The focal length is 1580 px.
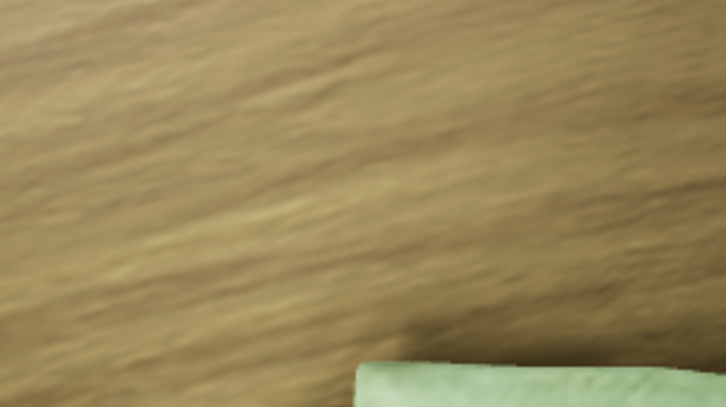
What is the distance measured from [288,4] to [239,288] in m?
0.046

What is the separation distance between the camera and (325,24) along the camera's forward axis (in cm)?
24.6

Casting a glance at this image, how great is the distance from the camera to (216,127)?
244mm

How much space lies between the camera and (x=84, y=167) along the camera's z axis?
0.245m

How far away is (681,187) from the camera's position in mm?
234

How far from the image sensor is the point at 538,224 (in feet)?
0.771

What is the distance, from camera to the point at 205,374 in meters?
0.235

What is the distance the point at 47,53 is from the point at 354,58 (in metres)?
0.049

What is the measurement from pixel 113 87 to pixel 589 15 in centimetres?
7.5

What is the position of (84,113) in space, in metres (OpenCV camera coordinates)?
(-0.043, -0.014, 0.247)

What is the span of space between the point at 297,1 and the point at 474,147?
37 mm

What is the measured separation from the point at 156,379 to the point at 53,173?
0.037 meters

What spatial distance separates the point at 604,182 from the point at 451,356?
0.035m

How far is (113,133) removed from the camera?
24.5 centimetres

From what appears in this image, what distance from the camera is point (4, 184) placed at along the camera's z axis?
0.805ft

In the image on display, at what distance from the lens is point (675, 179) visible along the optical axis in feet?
0.769

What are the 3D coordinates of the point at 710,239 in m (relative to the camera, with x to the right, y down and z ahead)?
(0.051, 0.005, 0.232)

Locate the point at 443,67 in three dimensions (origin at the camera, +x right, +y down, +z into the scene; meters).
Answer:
(0.012, -0.021, 0.242)
